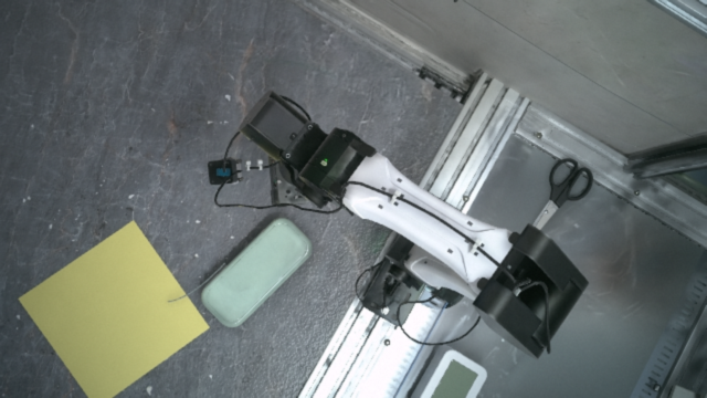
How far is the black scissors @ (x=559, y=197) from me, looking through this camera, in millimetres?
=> about 1088 millimeters
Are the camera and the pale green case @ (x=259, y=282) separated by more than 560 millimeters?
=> yes
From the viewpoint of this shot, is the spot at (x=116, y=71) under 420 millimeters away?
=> no
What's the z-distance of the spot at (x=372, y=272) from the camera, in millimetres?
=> about 1063 millimeters
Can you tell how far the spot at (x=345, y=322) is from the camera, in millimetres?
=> about 1053 millimeters
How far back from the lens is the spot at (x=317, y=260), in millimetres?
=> about 1056 millimeters
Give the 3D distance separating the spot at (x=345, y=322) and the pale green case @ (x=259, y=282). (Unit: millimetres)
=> about 148 millimeters
